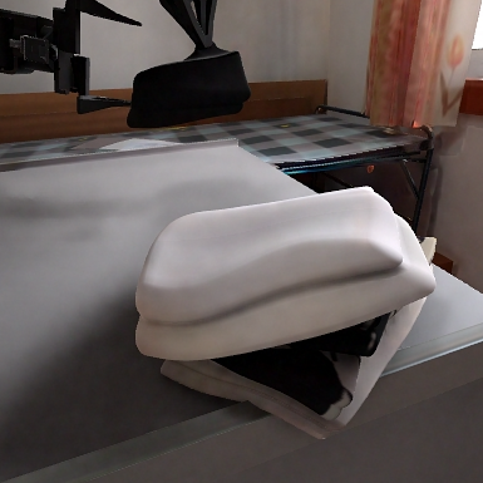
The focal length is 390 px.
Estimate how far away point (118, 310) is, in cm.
34.6
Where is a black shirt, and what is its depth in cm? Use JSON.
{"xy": [167, 94], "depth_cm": 47.7}
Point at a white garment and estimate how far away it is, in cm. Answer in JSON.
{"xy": [349, 233], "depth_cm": 20.9}
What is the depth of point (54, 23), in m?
0.485
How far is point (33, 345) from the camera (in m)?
0.307
